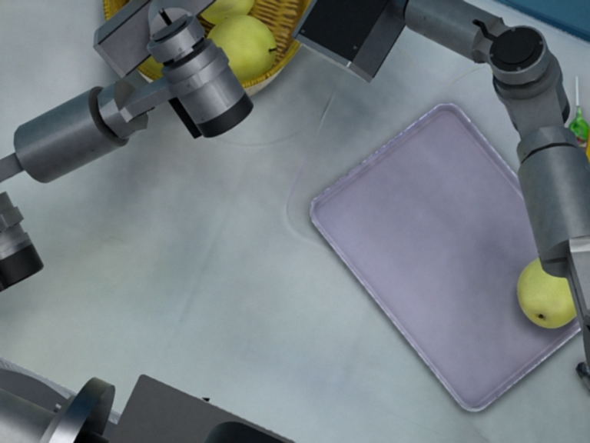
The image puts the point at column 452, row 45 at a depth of 121 cm.
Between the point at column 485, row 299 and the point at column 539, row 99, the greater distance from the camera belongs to the point at column 485, row 299.
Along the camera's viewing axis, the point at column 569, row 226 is 109 cm out.
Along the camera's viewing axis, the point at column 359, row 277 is 155 cm out.
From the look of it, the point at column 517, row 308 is 155 cm from the camera.
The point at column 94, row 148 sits 126 cm from the camera.
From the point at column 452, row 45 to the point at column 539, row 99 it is 9 cm.
